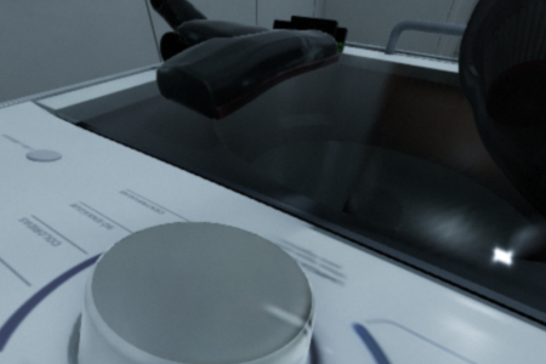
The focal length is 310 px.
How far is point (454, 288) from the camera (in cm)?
12.0
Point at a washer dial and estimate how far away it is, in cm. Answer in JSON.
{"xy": [235, 362], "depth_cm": 5.4}
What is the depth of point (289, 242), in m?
0.134
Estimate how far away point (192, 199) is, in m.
0.155
